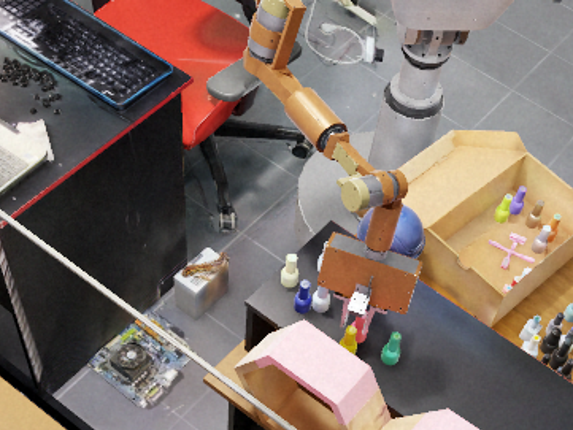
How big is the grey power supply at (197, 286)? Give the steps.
Physical size ≈ 22.2 cm
Edge pixels: (176, 306), (228, 259)
Size in pixels = sqrt((228 - 176)^2 + (306 - 259)^2) = 70 px
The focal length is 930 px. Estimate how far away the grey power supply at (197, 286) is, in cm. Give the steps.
Distance = focal length * physical size / size in pixels = 930 * 22.2 / 70 = 294.9 cm
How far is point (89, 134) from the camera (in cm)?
213.8
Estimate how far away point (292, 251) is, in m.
3.03
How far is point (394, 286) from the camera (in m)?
1.50
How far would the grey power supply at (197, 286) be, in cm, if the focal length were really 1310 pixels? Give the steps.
Distance = focal length * physical size / size in pixels = 1310 * 22.2 / 70 = 415.5 cm
